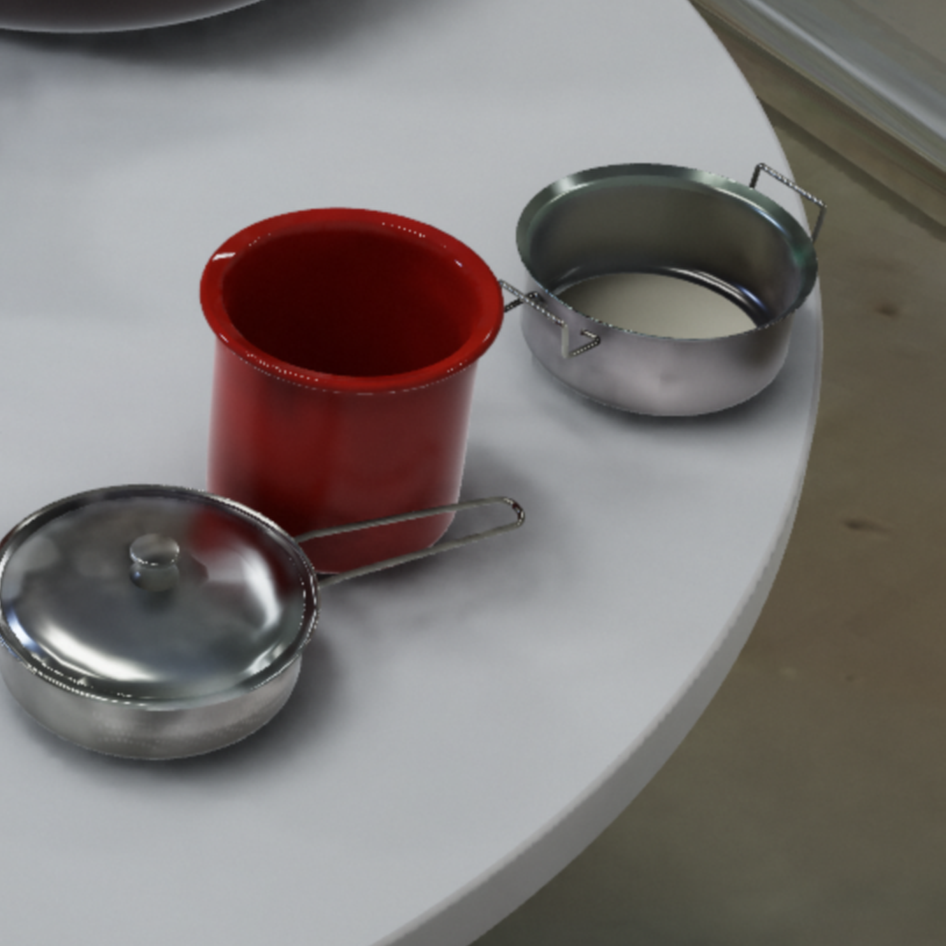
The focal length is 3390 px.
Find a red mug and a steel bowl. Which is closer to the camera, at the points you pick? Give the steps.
Red mug: pixel (309, 392), depth ≈ 99.3 cm
Steel bowl: pixel (680, 320), depth ≈ 115.4 cm
Depths: 99.3 < 115.4
Answer: red mug
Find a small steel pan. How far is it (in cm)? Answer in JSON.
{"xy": [169, 729], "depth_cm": 96.2}
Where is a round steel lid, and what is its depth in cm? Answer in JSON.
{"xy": [137, 562], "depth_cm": 97.2}
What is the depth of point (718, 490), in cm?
108.6
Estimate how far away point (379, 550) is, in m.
1.03
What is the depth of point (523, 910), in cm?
195.4
